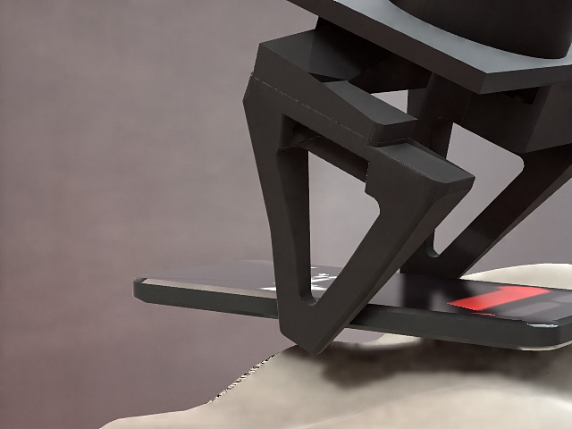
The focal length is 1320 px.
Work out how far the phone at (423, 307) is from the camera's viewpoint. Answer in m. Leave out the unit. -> 0.376
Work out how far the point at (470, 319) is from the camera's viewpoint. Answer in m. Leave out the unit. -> 0.363
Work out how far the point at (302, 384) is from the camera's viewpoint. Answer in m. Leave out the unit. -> 0.413
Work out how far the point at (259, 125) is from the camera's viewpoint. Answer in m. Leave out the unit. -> 0.369
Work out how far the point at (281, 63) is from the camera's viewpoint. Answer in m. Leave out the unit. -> 0.359
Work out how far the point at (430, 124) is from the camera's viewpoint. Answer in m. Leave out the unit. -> 0.446
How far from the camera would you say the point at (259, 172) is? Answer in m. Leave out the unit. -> 0.378
